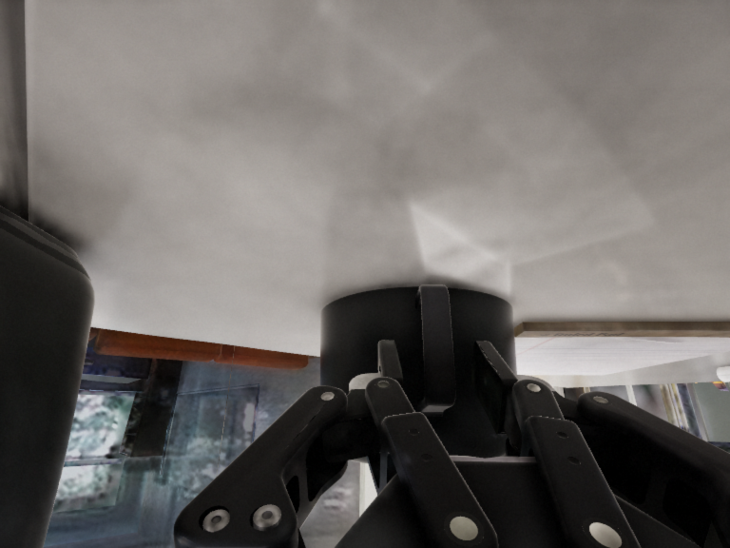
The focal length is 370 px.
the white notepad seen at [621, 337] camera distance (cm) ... 28.4
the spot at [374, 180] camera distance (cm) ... 10.9
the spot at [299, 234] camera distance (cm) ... 14.2
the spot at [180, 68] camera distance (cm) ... 7.4
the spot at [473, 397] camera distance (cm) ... 18.0
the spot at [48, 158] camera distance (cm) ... 10.1
